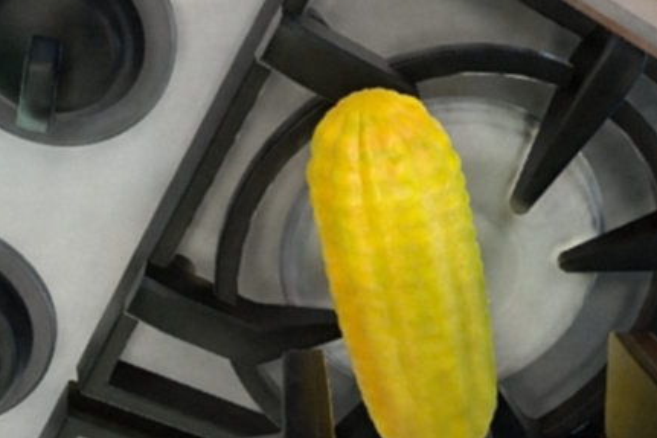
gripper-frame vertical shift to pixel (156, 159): 32 mm up
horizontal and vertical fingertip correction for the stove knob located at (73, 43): 73 mm to the left; 59 mm up
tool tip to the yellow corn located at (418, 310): 17 mm
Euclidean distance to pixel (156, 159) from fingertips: 89 mm
